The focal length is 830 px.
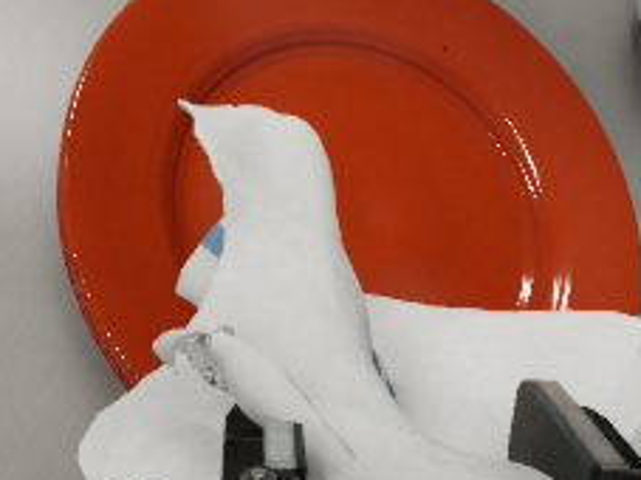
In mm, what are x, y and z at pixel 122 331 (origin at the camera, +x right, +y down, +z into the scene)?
(-70, 33, 289)

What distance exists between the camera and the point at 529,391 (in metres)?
0.16

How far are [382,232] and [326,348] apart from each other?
0.690ft

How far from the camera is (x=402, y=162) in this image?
384 millimetres

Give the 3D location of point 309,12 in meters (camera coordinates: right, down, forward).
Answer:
(-0.006, -0.098, 0.384)

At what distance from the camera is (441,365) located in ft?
0.74

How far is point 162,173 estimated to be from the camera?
1.081 feet

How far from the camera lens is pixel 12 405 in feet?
0.97

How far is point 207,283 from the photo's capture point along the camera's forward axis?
0.25 metres

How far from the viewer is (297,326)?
6.30 inches

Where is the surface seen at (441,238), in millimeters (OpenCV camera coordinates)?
(53, 1, 376)

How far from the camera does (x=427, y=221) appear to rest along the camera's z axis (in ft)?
1.24

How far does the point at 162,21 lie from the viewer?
13.69 inches
